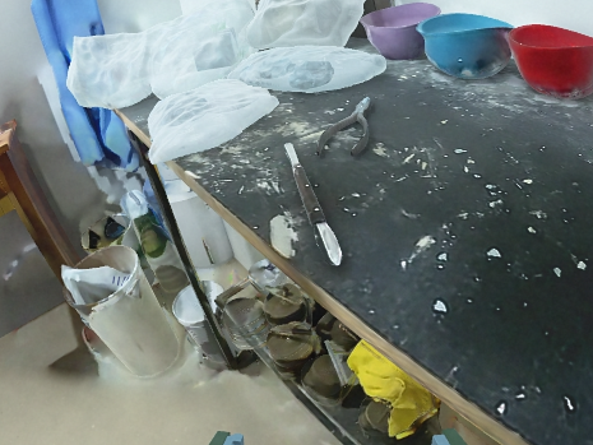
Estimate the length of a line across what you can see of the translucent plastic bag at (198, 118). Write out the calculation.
Actual size ≈ 15.2 cm
Endpoints: (150, 134), (271, 95)
Size in pixels = √((271 - 150)² + (134 - 95)²) = 127 px
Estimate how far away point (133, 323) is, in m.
1.076
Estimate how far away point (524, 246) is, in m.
0.222
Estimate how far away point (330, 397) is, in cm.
71.3
